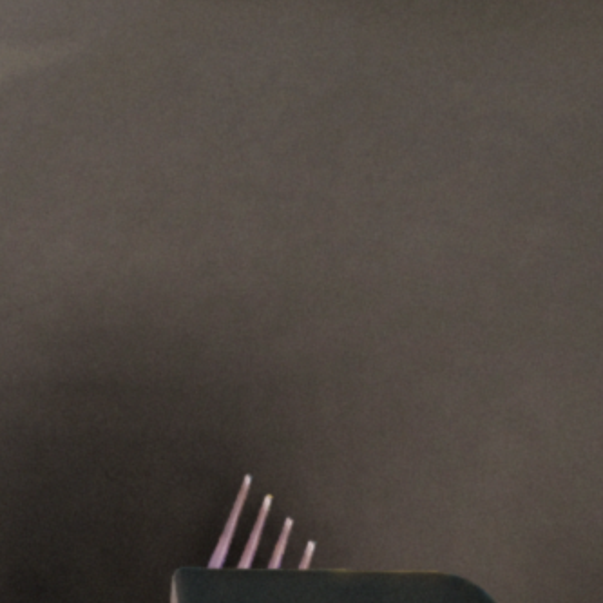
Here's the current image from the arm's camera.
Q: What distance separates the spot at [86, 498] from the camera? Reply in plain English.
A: Roughly 186 millimeters.
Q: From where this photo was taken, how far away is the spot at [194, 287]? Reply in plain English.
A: 206 millimeters from the camera.
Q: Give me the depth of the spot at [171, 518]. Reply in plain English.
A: I'd estimate 179 millimeters.
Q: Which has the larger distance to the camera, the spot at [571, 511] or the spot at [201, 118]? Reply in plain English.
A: I'd go with the spot at [201, 118].
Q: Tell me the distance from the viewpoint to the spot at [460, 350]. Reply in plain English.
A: About 182 millimeters.
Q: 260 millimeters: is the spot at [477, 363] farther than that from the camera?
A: No
